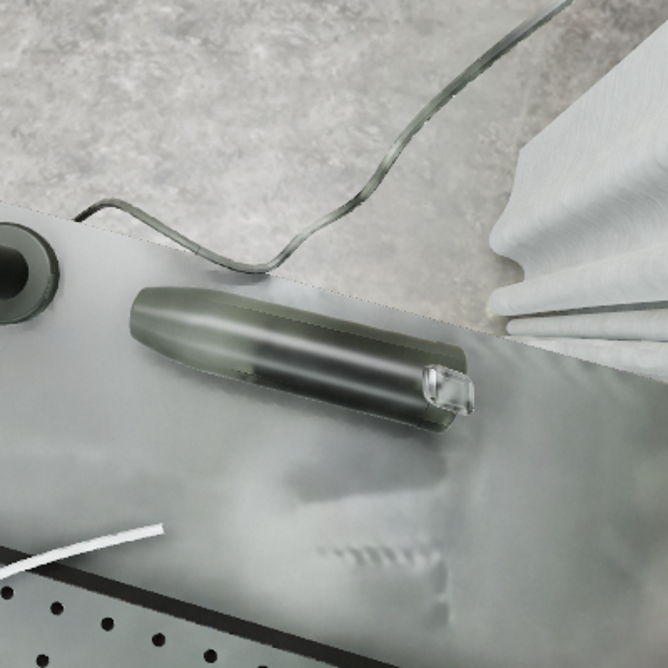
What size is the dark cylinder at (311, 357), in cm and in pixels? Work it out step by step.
Real size ≈ 14.9 cm
Endpoints: (130, 315), (473, 395)
Apparent size = √((473 - 130)² + (395 - 315)²) = 352 px
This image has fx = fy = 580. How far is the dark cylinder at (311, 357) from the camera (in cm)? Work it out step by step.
Distance = focal length · real size / apparent size = 580 · 14.9 / 352 = 24.6 cm
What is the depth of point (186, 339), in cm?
24.9
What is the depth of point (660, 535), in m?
0.27
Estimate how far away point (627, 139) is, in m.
0.73
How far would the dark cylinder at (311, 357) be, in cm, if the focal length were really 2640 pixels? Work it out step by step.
Distance = focal length · real size / apparent size = 2640 · 14.9 / 352 = 111.8 cm
